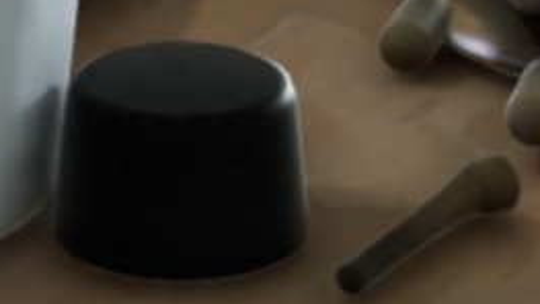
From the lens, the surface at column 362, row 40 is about 54.9 centimetres away.
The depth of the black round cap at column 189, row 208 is 47.5 centimetres.
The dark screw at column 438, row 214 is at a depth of 48.6 centimetres.
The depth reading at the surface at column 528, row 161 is 51.3 centimetres.
